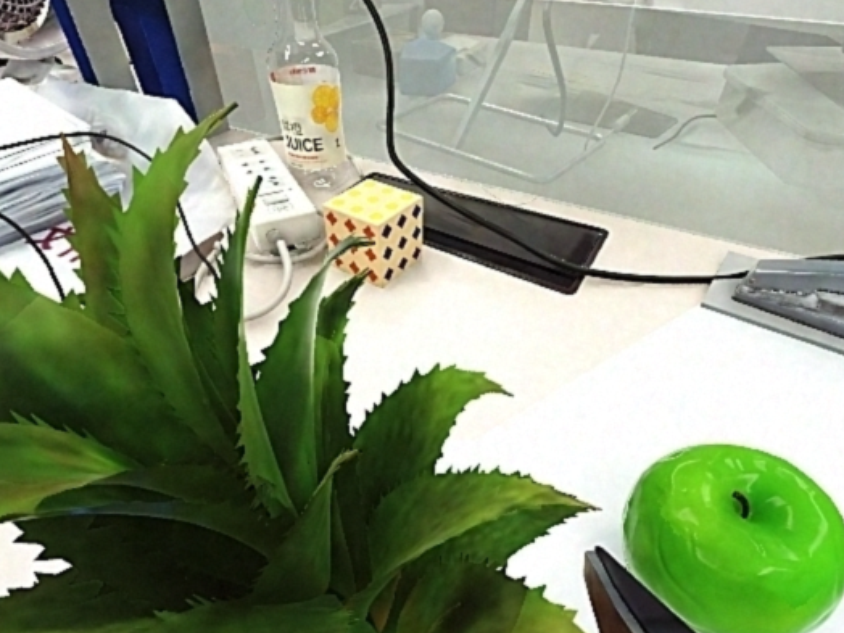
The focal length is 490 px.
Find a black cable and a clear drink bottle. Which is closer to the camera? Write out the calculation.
Black cable: pixel (434, 192), depth ~ 41.2 cm
Clear drink bottle: pixel (303, 113), depth ~ 45.8 cm
Compare the depths: 41.2 < 45.8
Closer: black cable
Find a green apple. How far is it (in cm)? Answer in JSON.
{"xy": [769, 517], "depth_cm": 18.9}
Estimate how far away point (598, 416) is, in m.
0.308
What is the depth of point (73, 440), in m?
0.042
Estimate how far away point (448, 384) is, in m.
0.080
